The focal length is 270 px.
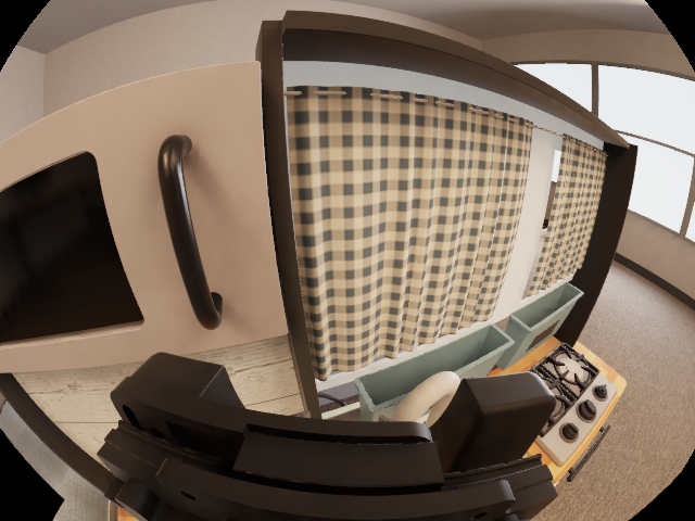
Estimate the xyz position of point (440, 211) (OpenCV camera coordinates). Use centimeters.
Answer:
(8.7, -4.6, 24.3)

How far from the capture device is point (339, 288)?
236 mm

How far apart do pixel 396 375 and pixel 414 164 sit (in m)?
0.28

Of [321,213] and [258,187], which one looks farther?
[321,213]

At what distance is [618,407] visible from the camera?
714mm

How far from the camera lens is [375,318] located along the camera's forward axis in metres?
0.27

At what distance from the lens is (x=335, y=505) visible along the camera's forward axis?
0.076 ft

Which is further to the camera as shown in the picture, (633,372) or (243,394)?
(633,372)

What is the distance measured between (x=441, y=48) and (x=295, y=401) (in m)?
0.32

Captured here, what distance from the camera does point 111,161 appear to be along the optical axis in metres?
0.09

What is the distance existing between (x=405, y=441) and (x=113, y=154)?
0.14 metres

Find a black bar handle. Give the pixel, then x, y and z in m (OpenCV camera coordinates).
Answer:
(570, 470), at (0.446, 0.420, 0.293)

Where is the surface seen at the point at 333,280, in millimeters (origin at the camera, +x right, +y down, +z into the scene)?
(-12, 17, 233)

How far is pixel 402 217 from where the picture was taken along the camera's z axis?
22.5cm

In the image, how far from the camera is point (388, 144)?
0.648ft

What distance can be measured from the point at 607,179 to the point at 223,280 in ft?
2.29

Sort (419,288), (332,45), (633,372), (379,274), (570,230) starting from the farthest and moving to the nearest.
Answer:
(633,372), (570,230), (419,288), (379,274), (332,45)

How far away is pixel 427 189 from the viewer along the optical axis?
0.22 m
